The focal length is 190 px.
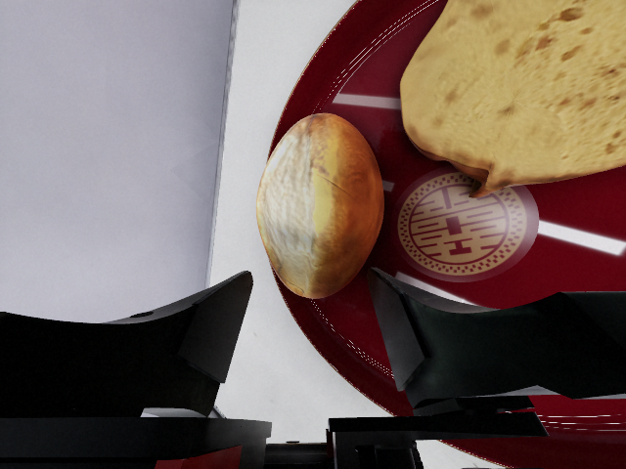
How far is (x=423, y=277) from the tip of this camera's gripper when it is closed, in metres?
0.088

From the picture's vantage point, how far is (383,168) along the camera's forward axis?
5.77 inches

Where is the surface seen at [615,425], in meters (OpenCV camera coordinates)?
(0.170, 0.108, 0.109)

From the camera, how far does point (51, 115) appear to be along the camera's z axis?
0.168 meters

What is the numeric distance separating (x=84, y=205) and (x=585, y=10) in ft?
1.241

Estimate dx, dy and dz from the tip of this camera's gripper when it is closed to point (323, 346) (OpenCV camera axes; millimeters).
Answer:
(14, 81, 42)

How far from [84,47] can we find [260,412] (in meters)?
0.464

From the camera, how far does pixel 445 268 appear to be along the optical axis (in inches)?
5.43

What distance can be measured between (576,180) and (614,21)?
0.211 ft

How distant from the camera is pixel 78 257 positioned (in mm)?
216

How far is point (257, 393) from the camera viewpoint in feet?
0.942

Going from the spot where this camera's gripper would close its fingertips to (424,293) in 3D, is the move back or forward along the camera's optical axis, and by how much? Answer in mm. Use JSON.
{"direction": "back", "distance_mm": 53}

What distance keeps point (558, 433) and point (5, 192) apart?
17.39 inches

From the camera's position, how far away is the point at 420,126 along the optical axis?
0.113 metres

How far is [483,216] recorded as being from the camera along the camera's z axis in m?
0.123

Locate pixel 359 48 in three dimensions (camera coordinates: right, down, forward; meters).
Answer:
(0.033, -0.132, 0.138)

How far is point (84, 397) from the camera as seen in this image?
0.145ft

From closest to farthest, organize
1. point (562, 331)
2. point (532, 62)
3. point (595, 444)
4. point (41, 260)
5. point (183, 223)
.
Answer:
point (562, 331) < point (532, 62) < point (595, 444) < point (41, 260) < point (183, 223)

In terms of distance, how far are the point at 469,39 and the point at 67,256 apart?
378 mm

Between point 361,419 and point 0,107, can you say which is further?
point 0,107

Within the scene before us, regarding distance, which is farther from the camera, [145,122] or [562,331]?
[145,122]

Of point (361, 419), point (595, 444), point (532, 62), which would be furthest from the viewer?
point (595, 444)

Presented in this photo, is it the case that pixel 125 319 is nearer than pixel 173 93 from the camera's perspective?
Yes

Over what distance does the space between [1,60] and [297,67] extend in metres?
0.218

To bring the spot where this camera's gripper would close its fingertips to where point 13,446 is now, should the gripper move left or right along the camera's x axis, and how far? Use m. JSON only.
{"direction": "left", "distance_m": 0.028}

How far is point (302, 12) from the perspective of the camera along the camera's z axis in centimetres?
16.3

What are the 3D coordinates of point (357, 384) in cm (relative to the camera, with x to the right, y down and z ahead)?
(3.8, 12.7, 16.5)
